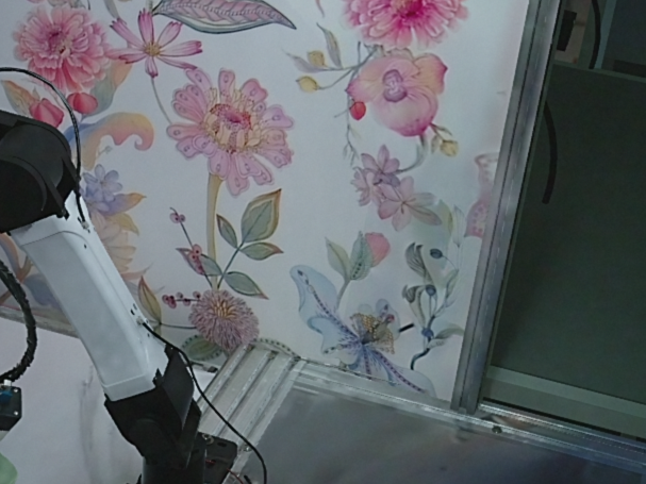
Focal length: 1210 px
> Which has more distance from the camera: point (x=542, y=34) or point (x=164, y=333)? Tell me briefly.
Of point (x=164, y=333) and point (x=542, y=34), the one with the larger depth is point (x=164, y=333).
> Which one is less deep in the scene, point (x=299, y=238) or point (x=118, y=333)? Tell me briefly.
Point (x=299, y=238) and point (x=118, y=333) differ in depth, and the closer of them is point (x=118, y=333).
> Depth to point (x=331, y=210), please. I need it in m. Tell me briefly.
The distance between the lens and point (x=331, y=210) is 1.39 m.
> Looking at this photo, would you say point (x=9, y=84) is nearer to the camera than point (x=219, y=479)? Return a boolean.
false
